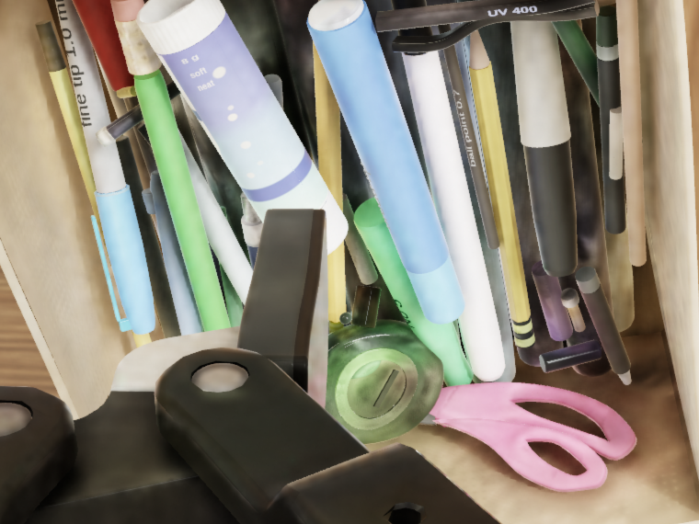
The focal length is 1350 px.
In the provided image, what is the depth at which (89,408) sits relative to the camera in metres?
0.449

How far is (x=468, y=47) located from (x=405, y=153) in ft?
0.152

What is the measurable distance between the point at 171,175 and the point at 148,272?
63 millimetres

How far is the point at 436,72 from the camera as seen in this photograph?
41.0cm

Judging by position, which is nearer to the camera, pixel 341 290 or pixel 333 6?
pixel 333 6

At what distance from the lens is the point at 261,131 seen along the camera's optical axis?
0.404 m

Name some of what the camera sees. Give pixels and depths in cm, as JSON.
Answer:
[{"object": "off-white marker", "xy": [542, 41], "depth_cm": 41.2}, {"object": "green pencil", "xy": [149, 60], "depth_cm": 40.3}, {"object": "glue stick", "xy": [243, 130], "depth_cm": 40.2}, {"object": "pink scissors", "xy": [499, 424], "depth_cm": 48.7}, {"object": "white marker", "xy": [434, 151], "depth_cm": 42.8}, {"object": "blue highlighter", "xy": [418, 222], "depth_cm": 42.8}]

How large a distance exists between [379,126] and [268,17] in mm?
57

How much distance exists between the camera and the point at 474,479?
0.492 metres

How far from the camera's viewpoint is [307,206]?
421mm

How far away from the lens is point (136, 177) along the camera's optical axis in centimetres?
46.5

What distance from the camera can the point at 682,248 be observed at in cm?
39.8

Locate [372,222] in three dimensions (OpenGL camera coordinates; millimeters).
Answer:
(8, 13, -447)

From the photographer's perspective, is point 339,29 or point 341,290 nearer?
point 339,29

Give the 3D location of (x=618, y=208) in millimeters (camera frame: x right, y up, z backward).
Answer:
(90, 18, -450)

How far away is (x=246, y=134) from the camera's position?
403 millimetres

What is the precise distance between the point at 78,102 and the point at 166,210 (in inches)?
1.74
